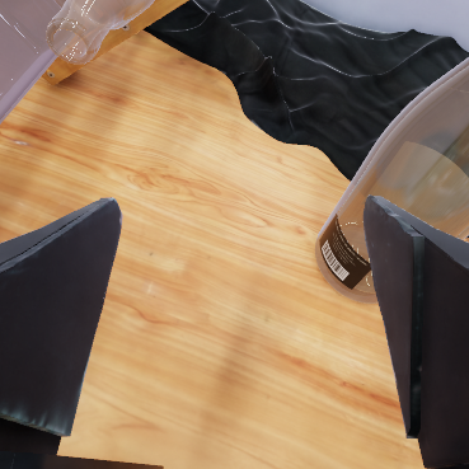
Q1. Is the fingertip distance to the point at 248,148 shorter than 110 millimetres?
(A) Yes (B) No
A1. B

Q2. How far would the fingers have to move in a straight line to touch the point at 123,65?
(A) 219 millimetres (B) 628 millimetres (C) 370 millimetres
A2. C

